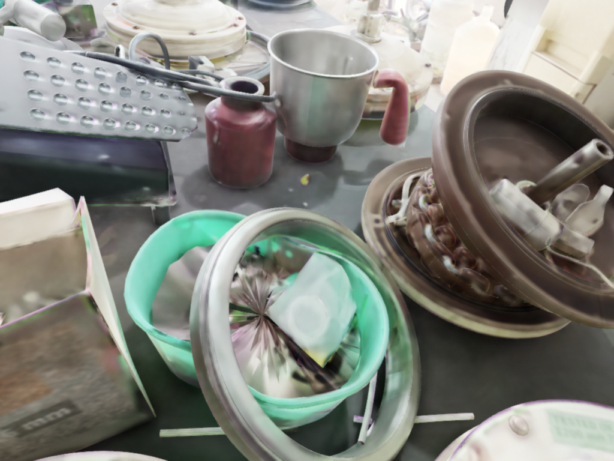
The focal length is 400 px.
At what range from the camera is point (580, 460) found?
0.18m

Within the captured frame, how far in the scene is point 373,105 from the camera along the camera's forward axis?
471 mm

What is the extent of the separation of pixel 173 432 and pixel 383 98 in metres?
0.39

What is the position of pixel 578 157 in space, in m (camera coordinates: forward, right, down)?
(0.248, 0.167, -0.045)

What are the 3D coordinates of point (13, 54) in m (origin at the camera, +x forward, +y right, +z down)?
(0.237, -0.173, -0.104)

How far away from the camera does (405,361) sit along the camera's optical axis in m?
0.26

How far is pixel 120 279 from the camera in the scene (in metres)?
0.30

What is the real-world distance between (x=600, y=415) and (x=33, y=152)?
1.137 feet

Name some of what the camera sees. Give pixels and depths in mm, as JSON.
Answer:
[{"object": "steel mug", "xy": [310, 84], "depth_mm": 357}, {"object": "grey metal ring", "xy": [402, 390], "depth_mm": 249}, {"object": "small red bottle", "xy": [227, 126], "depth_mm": 350}, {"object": "translucent packet", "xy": [328, 307], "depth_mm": 230}]

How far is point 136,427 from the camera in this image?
232 millimetres

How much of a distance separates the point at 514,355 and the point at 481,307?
5.1 centimetres

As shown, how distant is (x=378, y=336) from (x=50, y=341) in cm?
15.8

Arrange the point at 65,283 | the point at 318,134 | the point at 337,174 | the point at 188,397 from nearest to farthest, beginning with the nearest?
1. the point at 65,283
2. the point at 188,397
3. the point at 318,134
4. the point at 337,174

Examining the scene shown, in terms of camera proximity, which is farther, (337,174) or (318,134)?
(337,174)

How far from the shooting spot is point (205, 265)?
0.21 m

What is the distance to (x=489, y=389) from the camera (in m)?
0.28

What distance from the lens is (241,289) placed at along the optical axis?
0.868 feet

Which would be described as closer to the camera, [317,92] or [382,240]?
[382,240]
